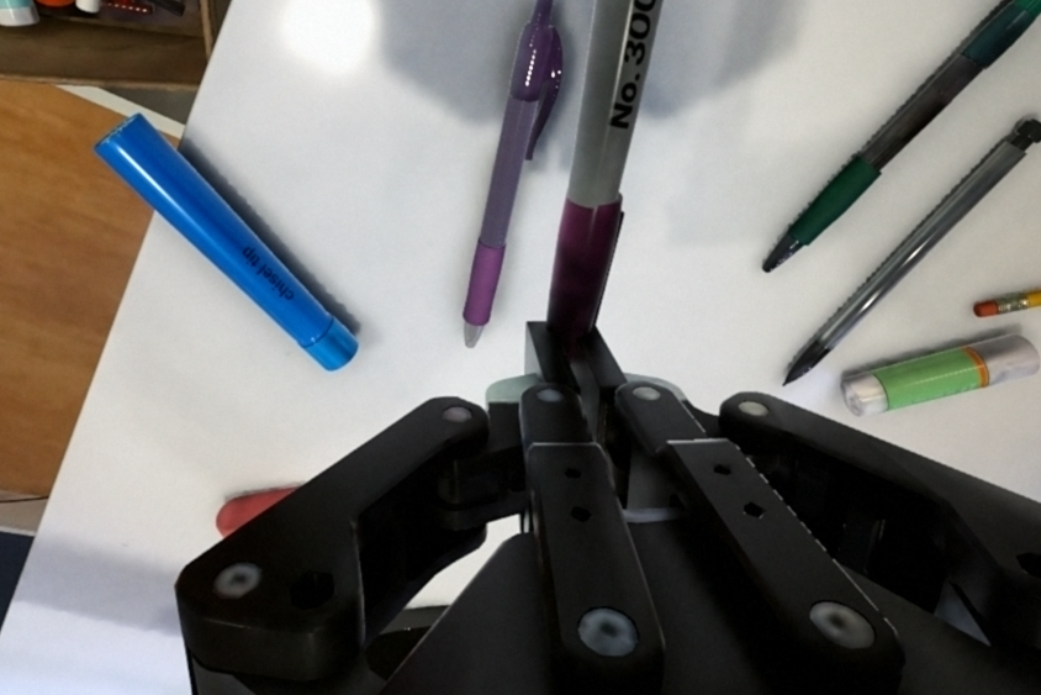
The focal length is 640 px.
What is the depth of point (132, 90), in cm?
49.7
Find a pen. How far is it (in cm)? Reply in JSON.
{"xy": [1032, 133], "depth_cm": 23.8}
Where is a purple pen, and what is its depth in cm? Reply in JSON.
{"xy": [538, 62], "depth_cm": 20.5}
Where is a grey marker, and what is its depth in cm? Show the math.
Pixel: (632, 22)
Edge pixels: (583, 85), (642, 97)
Size in the image = √((642 − 583)² + (97 − 85)²) = 60 px
True size ≈ 1.1 cm
Distance = focal length × true size ÷ size in the image = 640 × 1.1 ÷ 60 = 11.7 cm
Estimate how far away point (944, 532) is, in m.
0.094
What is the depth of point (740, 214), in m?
0.257
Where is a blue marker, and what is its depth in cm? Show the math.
Pixel: (273, 291)
Edge pixels: (113, 128), (321, 336)
Size in the image = √((321 − 113)² + (336 − 128)²) = 294 px
True size ≈ 10.1 cm
Distance = focal length × true size ÷ size in the image = 640 × 10.1 ÷ 294 = 22.0 cm
